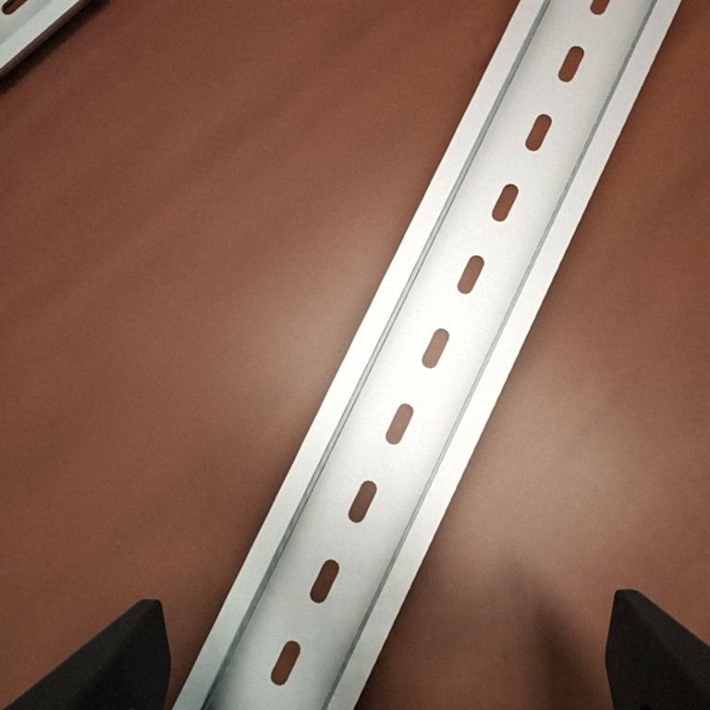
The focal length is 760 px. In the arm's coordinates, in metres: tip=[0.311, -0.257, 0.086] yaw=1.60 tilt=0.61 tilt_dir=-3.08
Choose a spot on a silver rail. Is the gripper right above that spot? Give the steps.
Silver rail: at (463, 232)
Going straight down, the gripper lands at: (392, 578)
Gap right in the picture ≈ 0.017 m
Gap up in the picture ≈ 0.081 m
Picture right, in the arm's axes = (cos(yaw), sin(yaw)) = (cos(1.60), sin(1.60)) = (-0.029, 1.000)
Picture up, in the arm's axes = (-sin(yaw), cos(yaw)) = (-1.000, -0.029)
Move = gap right * picture right + gap up * picture up = 0.017 * (-0.029, 1.000) + 0.081 * (-1.000, -0.029) = (-0.081, 0.015) m
Goal = tip + move = (0.311, -0.257) + (-0.081, 0.015) = (0.230, -0.242) m
Length of the move = sqrt((-0.081)^2 + 0.015^2) = 0.082 m
Lined up (within 0.02 m)? 0.082 >= 0.02, so no
